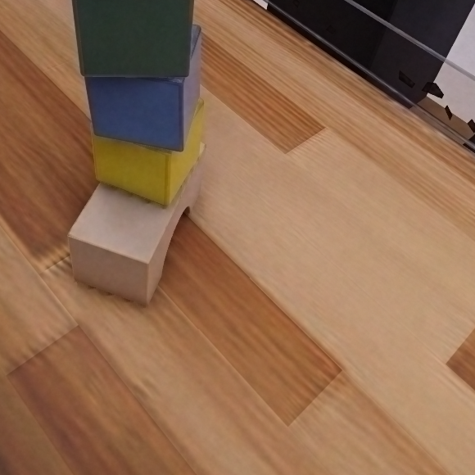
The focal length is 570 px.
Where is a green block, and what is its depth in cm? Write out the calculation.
Location: (157, 29)
Opposite edges: (74, 22), (192, 29)
Size in pixels = √((192 − 74)² + (29 − 22)²) = 118 px
Actual size ≈ 2.9 cm
Distance = focal length × actual size ÷ size in pixels = 570 × 2.9 ÷ 118 = 14.0 cm
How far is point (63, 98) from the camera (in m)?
0.274
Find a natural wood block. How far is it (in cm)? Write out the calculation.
Location: (117, 233)
Opposite edges: (94, 190), (175, 227)
Size in pixels = √((175 − 94)² + (227 − 190)²) = 89 px
Actual size ≈ 3.2 cm
Distance = focal length × actual size ÷ size in pixels = 570 × 3.2 ÷ 89 = 20.5 cm
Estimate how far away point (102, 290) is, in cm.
20.9
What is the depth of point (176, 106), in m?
0.165
